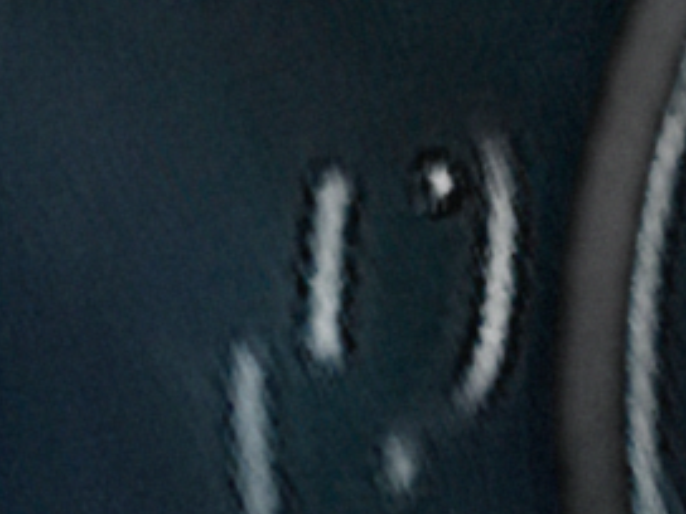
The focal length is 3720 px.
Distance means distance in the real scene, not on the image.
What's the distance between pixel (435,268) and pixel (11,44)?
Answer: approx. 48 millimeters
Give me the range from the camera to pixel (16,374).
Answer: approx. 230 millimeters
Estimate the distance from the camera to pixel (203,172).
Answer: approx. 248 millimeters
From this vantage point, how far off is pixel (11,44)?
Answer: approx. 232 millimeters
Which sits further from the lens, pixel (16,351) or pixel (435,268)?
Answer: pixel (435,268)
